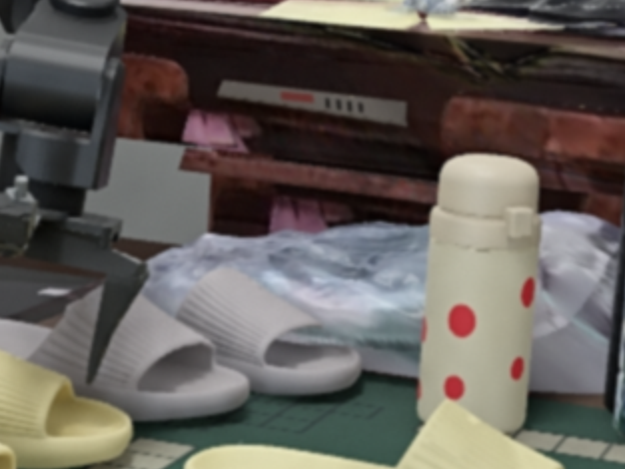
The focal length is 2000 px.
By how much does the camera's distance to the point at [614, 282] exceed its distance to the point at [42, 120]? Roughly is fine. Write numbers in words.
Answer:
Twenty-two centimetres
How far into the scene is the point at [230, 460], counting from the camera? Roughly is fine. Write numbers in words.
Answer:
One hundred twenty centimetres
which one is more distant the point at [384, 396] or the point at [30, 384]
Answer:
The point at [384, 396]
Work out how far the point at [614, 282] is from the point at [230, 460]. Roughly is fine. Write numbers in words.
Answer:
Thirty-eight centimetres
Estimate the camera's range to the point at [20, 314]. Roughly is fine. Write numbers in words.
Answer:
One hundred sixty-six centimetres
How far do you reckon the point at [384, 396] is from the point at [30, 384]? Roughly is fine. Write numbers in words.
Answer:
Thirty-one centimetres
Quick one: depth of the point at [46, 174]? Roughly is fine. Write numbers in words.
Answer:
One hundred twenty-one centimetres
